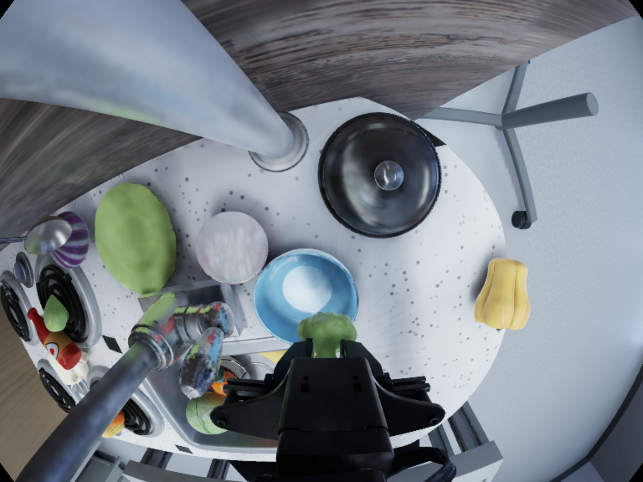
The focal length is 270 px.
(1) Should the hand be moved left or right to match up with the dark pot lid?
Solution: right
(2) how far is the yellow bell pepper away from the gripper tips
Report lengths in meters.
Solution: 0.140 meters
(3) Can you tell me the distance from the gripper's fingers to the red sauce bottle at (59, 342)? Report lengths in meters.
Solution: 0.319 meters
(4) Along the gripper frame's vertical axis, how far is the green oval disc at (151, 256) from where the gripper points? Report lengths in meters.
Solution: up: 0.050 meters
